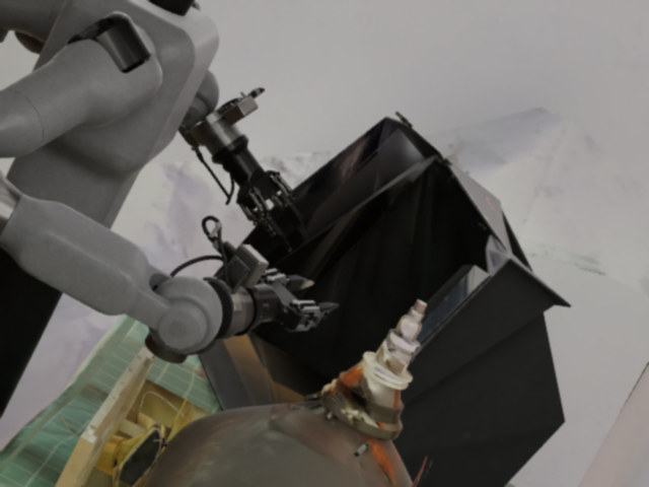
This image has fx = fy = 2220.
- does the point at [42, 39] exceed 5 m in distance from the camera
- no
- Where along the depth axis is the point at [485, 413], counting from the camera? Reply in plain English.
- Relative to the camera, the point at [485, 413] sits at a depth of 3.58 m.
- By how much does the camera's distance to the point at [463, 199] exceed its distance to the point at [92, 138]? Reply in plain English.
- The depth of the point at [463, 199] exceeds that of the point at [92, 138] by 0.84 m.
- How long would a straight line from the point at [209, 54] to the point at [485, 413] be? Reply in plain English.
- Measured in 3D, the distance from the point at [209, 54] to the point at [485, 413] is 0.80 m.
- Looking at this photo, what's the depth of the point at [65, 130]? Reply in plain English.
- The distance from the camera to the point at [65, 130] is 2.87 m.
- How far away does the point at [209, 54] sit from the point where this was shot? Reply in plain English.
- In this image, the depth of the point at [209, 54] is roughly 3.18 m.
